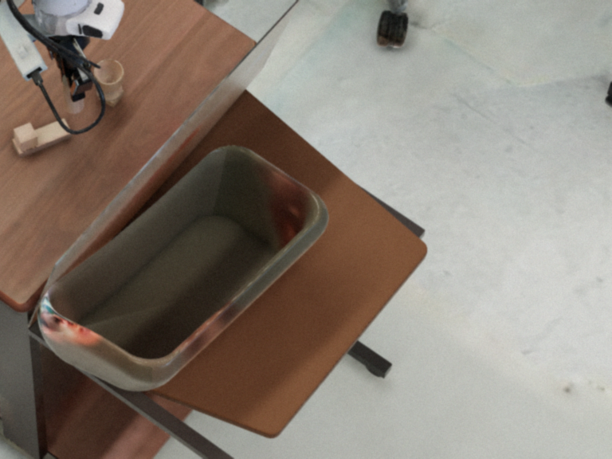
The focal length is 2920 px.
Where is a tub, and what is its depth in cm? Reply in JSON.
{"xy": [206, 257], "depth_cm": 462.5}
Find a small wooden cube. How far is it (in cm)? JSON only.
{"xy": [29, 139], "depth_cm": 451.1}
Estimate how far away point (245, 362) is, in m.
4.547
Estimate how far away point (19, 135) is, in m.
4.514
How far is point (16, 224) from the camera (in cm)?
449.3
